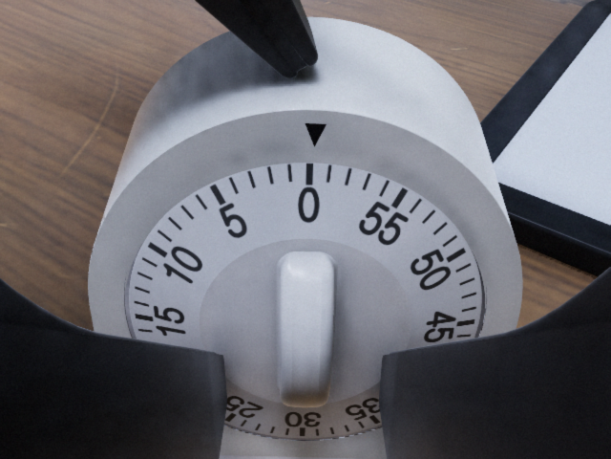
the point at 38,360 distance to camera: 3.9cm.
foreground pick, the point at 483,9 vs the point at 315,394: The point at 315,394.
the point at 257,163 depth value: 9.4cm.
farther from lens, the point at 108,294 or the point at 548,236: The point at 548,236.
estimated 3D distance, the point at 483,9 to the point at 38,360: 35.6cm.
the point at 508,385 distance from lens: 4.8cm.
